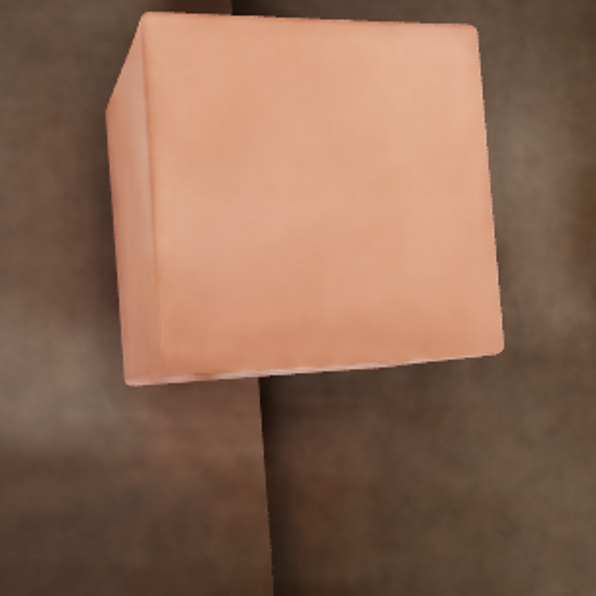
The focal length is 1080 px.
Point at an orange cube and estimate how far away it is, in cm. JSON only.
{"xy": [342, 163], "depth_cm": 10.7}
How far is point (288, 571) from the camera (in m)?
0.144
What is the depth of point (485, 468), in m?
0.154
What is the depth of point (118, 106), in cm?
12.3
